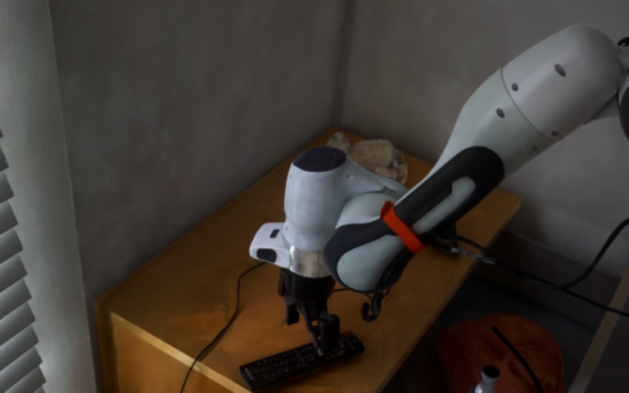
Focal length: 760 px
Is the distance from the camera to the surface at 619,8 greater than the distance to the surface at 118,168? Reply YES or NO.
Answer: YES
The black remote control at 273,365 — depth?
Answer: 3.9 feet
Looking at this photo, what's the depth of the surface at 437,239?
Answer: 4.9 feet
How far off is the surface at 88,68 from whoever took this picture?
Answer: 3.7 feet
What's the range from the camera to the surface at 331,372?
Answer: 4.0 feet
